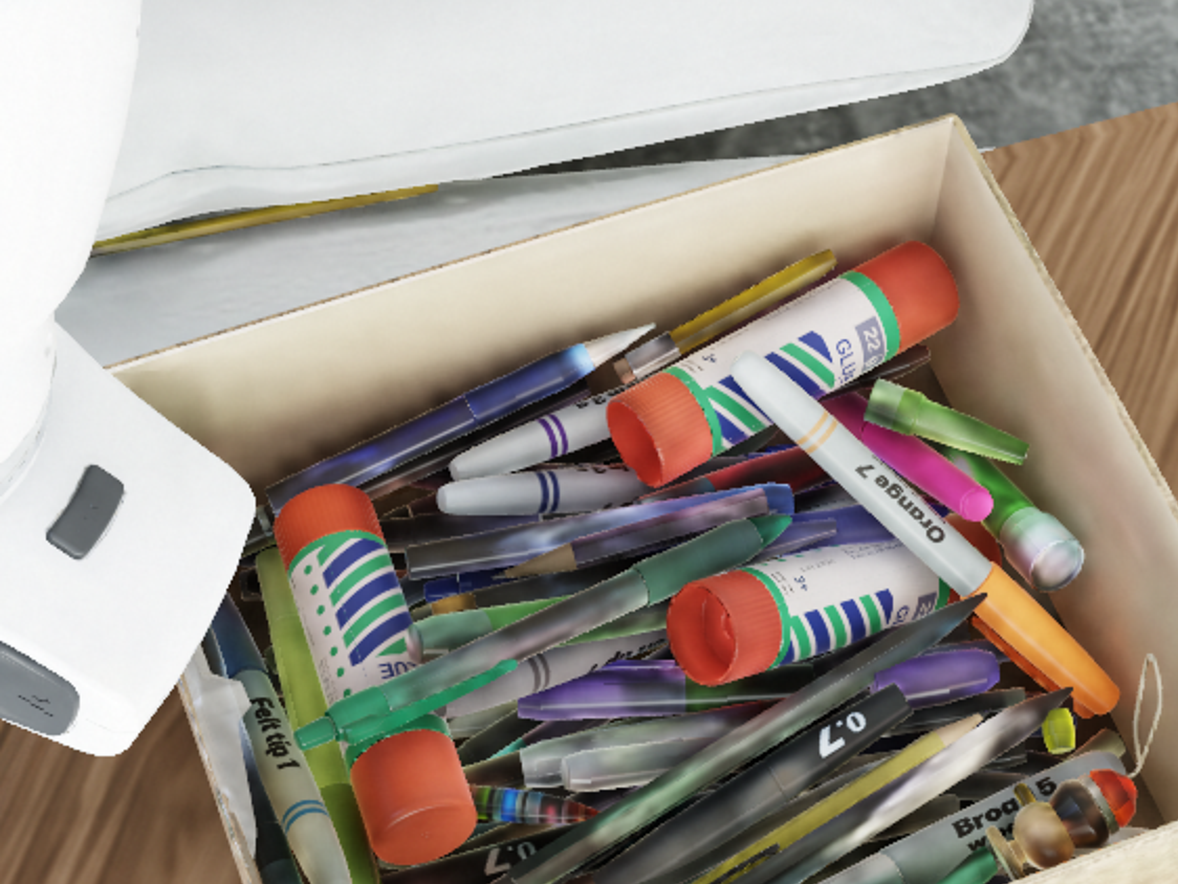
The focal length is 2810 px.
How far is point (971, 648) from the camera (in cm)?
74.2
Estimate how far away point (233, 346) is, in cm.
69.1
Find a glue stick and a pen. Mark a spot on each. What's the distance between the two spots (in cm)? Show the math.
Glue stick: at (675, 409), depth ≈ 72.0 cm
Pen: at (738, 535), depth ≈ 70.6 cm
Difference across the image ≈ 3.5 cm
Depth difference = 72.0 − 70.6 = 1.4 cm
Total distance = √(difference across the image² + depth difference²) = √(3.5² + 1.4²) = 3.8 cm
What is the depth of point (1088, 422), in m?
0.708
